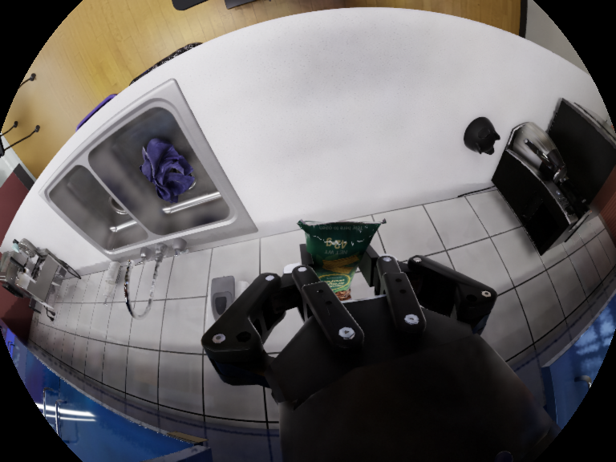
The depth of the steel coffee carafe at 538,153 is 0.372 m.
From the camera's viewpoint, the farther of the purple cloth at 152,169 and the clear soap pump bottle at 112,268 is the clear soap pump bottle.
Relative to the camera, pixel 259,16 sits at a depth of 0.742 m.
The z-distance from the camera to pixel 374,24 is 0.286 m.
Judging by eye, the black bowl at 480,141 is 0.462 m from the camera.
Measured from the camera, the silver espresso machine at 58,267 is 0.729 m away.
Of the pair the coffee maker at 540,219 and pixel 126,90, the one farther out is the coffee maker at 540,219.
